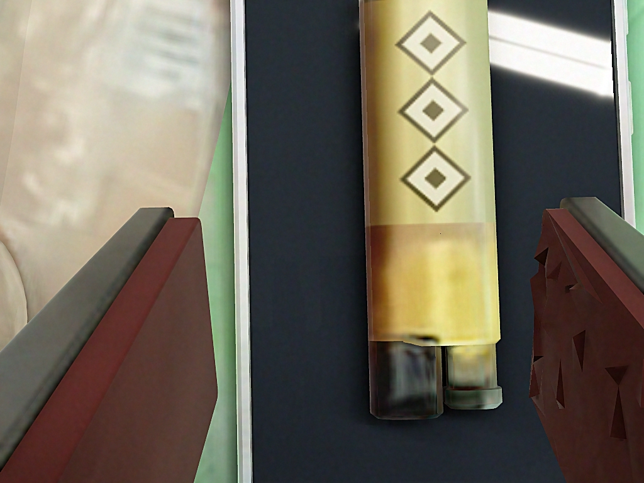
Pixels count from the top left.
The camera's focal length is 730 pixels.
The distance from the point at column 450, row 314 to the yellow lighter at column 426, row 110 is 3.7 cm.
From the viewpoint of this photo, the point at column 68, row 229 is 15.5 cm away.
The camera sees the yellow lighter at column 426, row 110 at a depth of 13.3 cm.
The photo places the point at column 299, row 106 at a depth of 14.3 cm.
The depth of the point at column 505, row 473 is 13.8 cm.
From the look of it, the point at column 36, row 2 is 15.8 cm from the camera.
